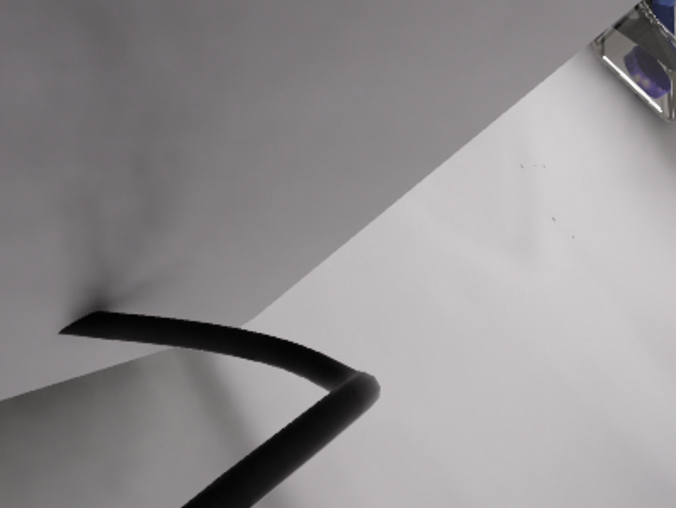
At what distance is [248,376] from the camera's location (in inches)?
18.03

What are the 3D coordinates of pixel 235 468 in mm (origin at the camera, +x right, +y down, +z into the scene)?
(-16, 33, 192)

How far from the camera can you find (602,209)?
738 mm

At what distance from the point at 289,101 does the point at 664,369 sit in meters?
0.488

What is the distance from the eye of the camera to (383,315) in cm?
53.4

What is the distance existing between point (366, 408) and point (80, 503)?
0.180 m

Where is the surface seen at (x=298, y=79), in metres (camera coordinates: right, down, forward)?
(-0.007, -0.033, 0.235)

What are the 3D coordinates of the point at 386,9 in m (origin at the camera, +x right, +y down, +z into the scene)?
(0.009, -0.045, 0.227)

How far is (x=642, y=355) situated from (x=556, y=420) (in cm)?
11.5

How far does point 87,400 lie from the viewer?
40.2 centimetres

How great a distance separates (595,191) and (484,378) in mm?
227

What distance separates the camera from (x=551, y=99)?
0.775 metres

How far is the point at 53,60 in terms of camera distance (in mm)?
178

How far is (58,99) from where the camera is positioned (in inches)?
7.46

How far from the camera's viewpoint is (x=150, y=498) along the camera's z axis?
397 mm

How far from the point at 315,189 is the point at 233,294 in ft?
0.212

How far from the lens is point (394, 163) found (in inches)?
12.83
